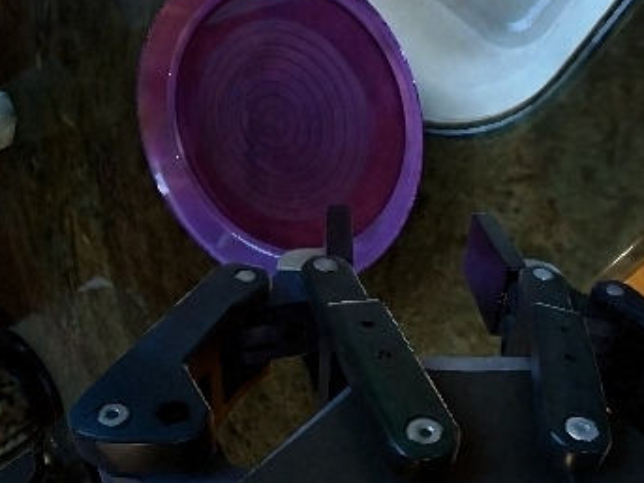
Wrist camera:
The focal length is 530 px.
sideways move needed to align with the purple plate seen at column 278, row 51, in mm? 51 mm to the left
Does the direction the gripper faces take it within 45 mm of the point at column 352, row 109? Yes
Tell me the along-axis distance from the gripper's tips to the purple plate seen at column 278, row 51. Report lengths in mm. 133 mm
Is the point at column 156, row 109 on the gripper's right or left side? Left
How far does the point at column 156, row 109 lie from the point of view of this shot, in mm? 319 mm
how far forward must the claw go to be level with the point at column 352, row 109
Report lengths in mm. 111 mm
